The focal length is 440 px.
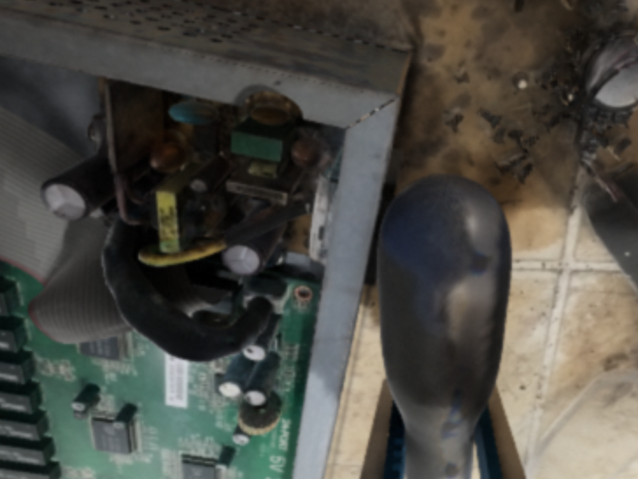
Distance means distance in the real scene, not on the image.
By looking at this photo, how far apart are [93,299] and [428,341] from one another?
0.281ft

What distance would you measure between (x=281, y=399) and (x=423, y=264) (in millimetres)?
127

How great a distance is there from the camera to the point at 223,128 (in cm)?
12.4

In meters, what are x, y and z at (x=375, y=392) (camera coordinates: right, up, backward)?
(0.028, -0.061, -0.192)

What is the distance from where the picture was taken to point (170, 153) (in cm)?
12.3

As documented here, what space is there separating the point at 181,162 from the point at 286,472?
15.4 centimetres

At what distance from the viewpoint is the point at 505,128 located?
11.2 cm

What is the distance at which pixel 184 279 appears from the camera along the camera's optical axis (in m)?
0.136

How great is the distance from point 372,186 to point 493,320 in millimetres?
37

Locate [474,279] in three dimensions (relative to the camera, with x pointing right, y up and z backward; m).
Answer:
(0.030, -0.007, -0.080)

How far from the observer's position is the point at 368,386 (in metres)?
0.191

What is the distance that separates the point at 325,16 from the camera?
112 millimetres

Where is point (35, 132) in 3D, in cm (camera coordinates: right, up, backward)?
(-7.2, 3.1, -13.9)

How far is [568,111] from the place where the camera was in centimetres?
10.8

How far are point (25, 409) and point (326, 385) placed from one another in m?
0.141

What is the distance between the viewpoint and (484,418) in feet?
0.397

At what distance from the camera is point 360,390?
0.194 metres
